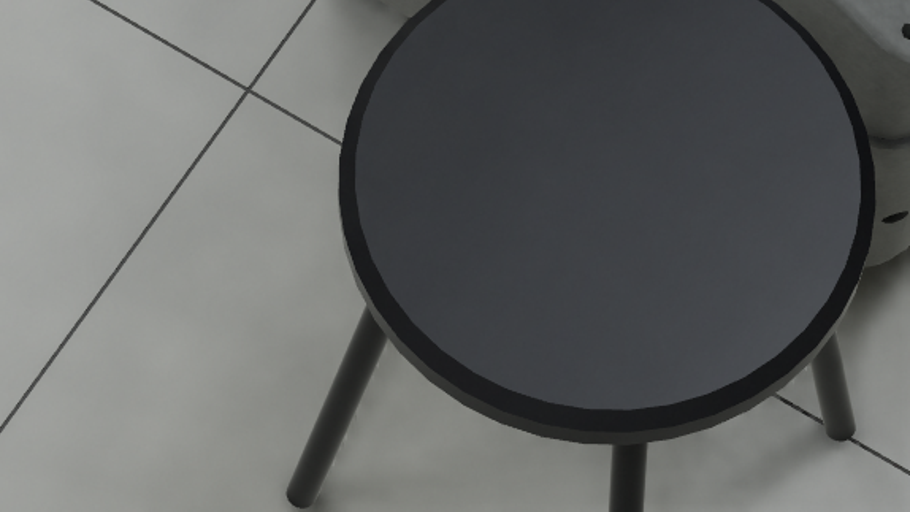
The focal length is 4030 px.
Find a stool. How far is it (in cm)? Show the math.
Pixel: (539, 171)
Edge pixels: (339, 216), (865, 262)
Size in pixels = √((865 - 339)² + (262 - 216)²) = 528 px
Physical size ≈ 31.1 cm
Distance = focal length · physical size / size in pixels = 4030 · 31.1 / 528 = 237.4 cm
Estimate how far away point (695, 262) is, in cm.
236.3
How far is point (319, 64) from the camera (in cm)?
294.3
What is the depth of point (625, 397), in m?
2.326
